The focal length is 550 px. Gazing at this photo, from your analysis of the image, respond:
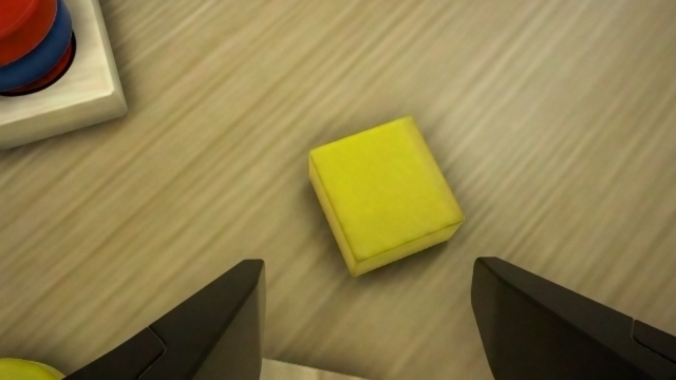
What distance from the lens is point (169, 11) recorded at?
0.580 feet

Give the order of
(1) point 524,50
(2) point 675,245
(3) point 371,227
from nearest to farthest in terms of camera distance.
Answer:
(3) point 371,227, (2) point 675,245, (1) point 524,50

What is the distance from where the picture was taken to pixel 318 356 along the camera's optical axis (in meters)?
0.14

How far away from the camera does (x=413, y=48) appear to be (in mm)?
176

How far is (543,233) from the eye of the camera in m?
0.15

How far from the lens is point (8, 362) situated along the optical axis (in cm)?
12.6

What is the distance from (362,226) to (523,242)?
49 mm

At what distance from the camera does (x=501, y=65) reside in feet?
0.57

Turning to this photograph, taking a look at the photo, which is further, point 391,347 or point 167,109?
point 167,109

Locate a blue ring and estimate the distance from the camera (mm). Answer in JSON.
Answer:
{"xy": [53, 44], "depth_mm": 147}

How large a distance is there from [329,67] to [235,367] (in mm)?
112

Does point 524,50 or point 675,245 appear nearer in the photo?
point 675,245

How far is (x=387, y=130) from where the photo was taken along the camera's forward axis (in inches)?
5.67

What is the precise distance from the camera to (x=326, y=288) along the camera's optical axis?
14.6cm

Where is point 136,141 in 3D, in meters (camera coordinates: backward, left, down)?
(-0.159, 0.058, -0.014)

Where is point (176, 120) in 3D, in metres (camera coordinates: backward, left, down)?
(-0.162, 0.047, -0.020)

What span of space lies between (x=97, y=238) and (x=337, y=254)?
0.07 m

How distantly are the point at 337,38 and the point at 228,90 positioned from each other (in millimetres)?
39

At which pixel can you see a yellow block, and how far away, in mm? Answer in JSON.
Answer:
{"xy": [376, 178], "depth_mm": 139}
